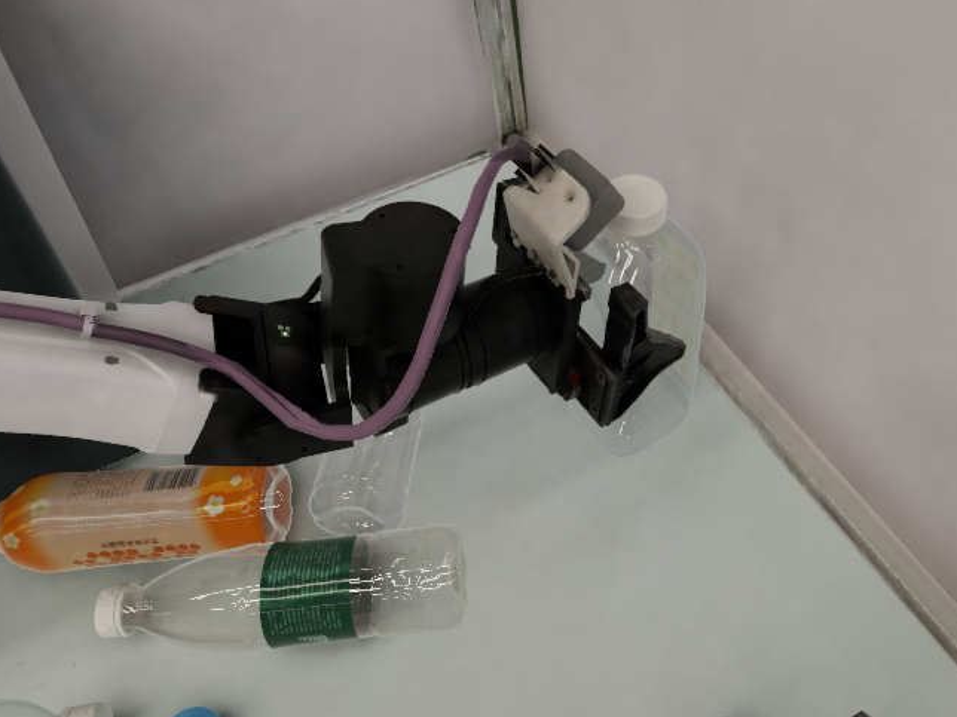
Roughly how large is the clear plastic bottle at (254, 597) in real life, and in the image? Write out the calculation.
Actual size ~ 22.3 cm
Edges: (114, 612), (468, 575)
Size in the image = sqrt((468 - 114)**2 + (612 - 575)**2) = 356 px
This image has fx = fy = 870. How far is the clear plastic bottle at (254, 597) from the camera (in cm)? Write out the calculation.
Distance from the camera = focal length * actual size / size in the image = 870 * 22.3 / 356 = 54.5 cm
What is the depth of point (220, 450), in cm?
43.9
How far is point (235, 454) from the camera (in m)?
0.45
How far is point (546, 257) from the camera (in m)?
0.49
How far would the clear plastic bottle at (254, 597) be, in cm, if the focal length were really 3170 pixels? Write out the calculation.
Distance from the camera = focal length * actual size / size in the image = 3170 * 22.3 / 356 = 198.6 cm
